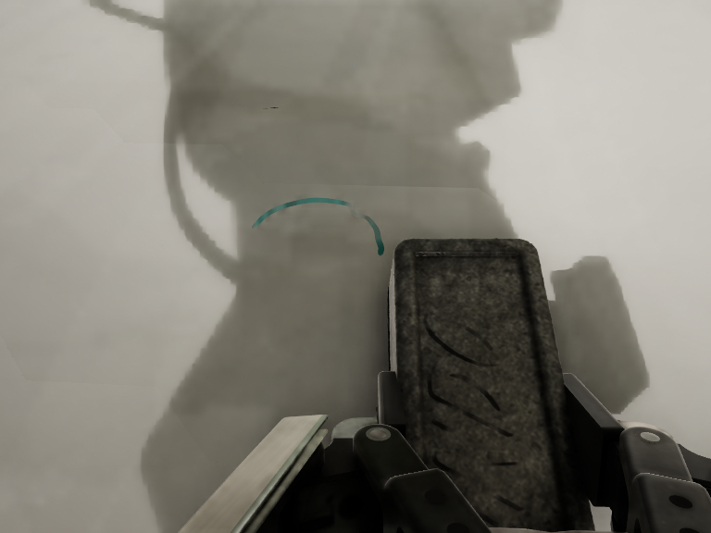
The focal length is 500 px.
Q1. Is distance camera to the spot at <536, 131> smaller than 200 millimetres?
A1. No

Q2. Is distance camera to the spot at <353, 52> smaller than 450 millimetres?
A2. Yes

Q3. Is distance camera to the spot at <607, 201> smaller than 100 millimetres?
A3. No

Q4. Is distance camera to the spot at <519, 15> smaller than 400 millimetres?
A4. Yes

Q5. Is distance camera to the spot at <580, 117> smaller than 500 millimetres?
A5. Yes

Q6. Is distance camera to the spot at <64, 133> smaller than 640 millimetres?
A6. Yes

